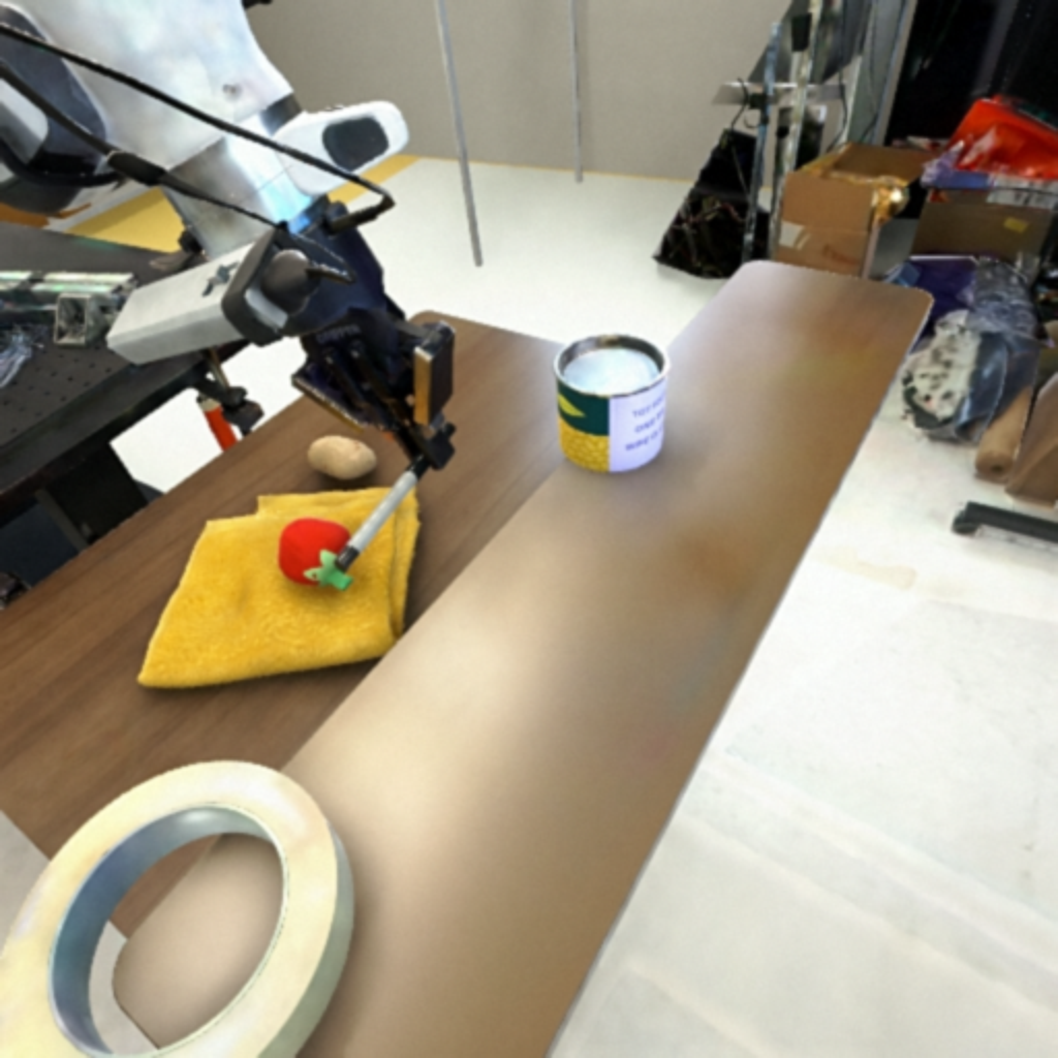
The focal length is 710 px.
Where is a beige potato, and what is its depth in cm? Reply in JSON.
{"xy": [348, 455], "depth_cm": 61.9}
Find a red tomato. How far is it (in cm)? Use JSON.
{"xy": [313, 567], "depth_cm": 49.0}
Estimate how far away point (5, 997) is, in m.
0.227
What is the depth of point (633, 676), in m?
0.321
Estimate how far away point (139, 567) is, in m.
0.588
